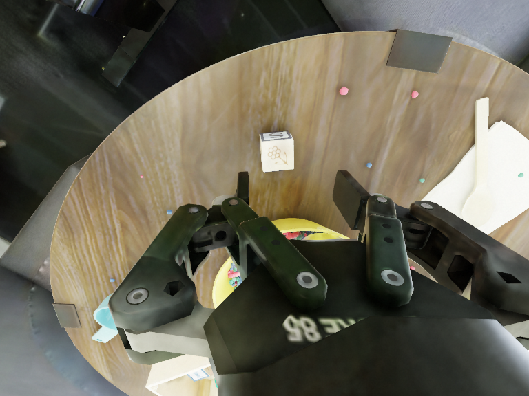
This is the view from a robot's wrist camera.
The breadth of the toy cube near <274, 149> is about 3.0 centimetres.
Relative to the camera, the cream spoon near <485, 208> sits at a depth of 29.7 centimetres.
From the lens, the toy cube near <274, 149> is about 23.0 centimetres away.
